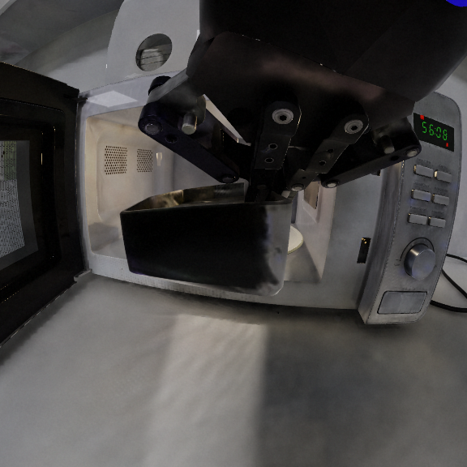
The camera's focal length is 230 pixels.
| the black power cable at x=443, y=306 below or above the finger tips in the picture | below |
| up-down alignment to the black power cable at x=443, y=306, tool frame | 10.6 centimeters down |
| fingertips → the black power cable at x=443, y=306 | 31.1 centimeters |
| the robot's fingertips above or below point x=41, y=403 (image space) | above |
